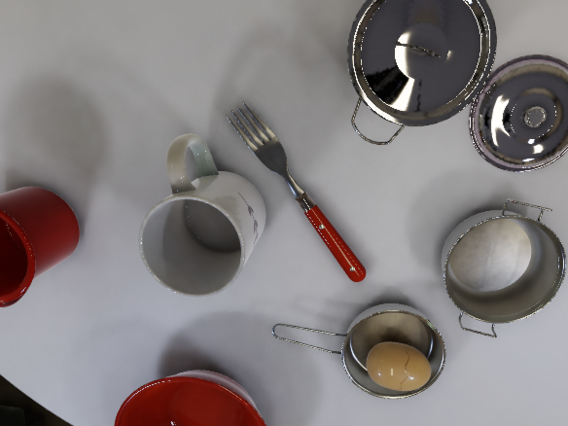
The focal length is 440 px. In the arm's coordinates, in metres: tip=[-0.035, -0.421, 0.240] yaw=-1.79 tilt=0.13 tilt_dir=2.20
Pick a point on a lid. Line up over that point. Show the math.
Lid: pixel (407, 58)
Where the gripper would land: (325, 157)
Offset right in the picture ≈ 0.056 m
Offset up in the picture ≈ 0.078 m
Picture right, in the arm's axes = (cos(yaw), sin(yaw)) = (cos(-1.79), sin(-1.79)) = (-0.217, -0.976)
Picture up, in the arm's axes = (-sin(yaw), cos(yaw)) = (0.976, -0.217)
Move = offset right · picture right + offset up · picture up = 0.056 · (-0.217, -0.976) + 0.078 · (0.976, -0.217) = (0.064, -0.072) m
Goal = tip + move = (-0.035, -0.421) + (0.064, -0.072) = (0.029, -0.493) m
Distance to move = √(0.064² + (-0.072)²) = 0.096 m
Lined up before the move (within 0.02 m)? 0.096 ≥ 0.02, so no
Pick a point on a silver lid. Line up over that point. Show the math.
Silver lid: pixel (514, 118)
Where the gripper would land: (325, 157)
Offset right in the picture ≈ 0.154 m
Offset up in the picture ≈ 0.036 m
Picture right, in the arm's axes = (cos(yaw), sin(yaw)) = (cos(-1.79), sin(-1.79)) = (-0.217, -0.976)
Picture up, in the arm's axes = (-sin(yaw), cos(yaw)) = (0.976, -0.217)
Move = offset right · picture right + offset up · picture up = 0.154 · (-0.217, -0.976) + 0.036 · (0.976, -0.217) = (0.002, -0.158) m
Goal = tip + move = (-0.035, -0.421) + (0.002, -0.158) = (-0.033, -0.579) m
Distance to move = √(0.002² + (-0.158)²) = 0.158 m
Lined up before the move (within 0.02 m)? 0.158 ≥ 0.02, so no
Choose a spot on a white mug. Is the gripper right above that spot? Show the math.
White mug: pixel (195, 218)
Where the gripper would land: (325, 157)
Offset right in the picture ≈ -0.122 m
Offset up in the picture ≈ -0.059 m
Picture right, in the arm's axes = (cos(yaw), sin(yaw)) = (cos(-1.79), sin(-1.79)) = (-0.217, -0.976)
Picture up, in the arm's axes = (-sin(yaw), cos(yaw)) = (0.976, -0.217)
Move = offset right · picture right + offset up · picture up = -0.122 · (-0.217, -0.976) + (-0.059) · (0.976, -0.217) = (-0.031, 0.132) m
Goal = tip + move = (-0.035, -0.421) + (-0.031, 0.132) = (-0.066, -0.289) m
Distance to move = √((-0.031)² + 0.132²) = 0.136 m
Lined up (within 0.02 m)? 0.136 ≥ 0.02, so no
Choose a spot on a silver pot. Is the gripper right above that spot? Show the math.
Silver pot: pixel (518, 268)
Where the gripper would land: (325, 157)
Offset right in the picture ≈ 0.183 m
Offset up in the picture ≈ -0.101 m
Picture right, in the arm's axes = (cos(yaw), sin(yaw)) = (cos(-1.79), sin(-1.79)) = (-0.217, -0.976)
Picture up, in the arm's axes = (-sin(yaw), cos(yaw)) = (0.976, -0.217)
Move = offset right · picture right + offset up · picture up = 0.183 · (-0.217, -0.976) + (-0.101) · (0.976, -0.217) = (-0.138, -0.157) m
Goal = tip + move = (-0.035, -0.421) + (-0.138, -0.157) = (-0.173, -0.578) m
Distance to move = √((-0.138)² + (-0.157)²) = 0.209 m
Lined up (within 0.02 m)? 0.209 ≥ 0.02, so no
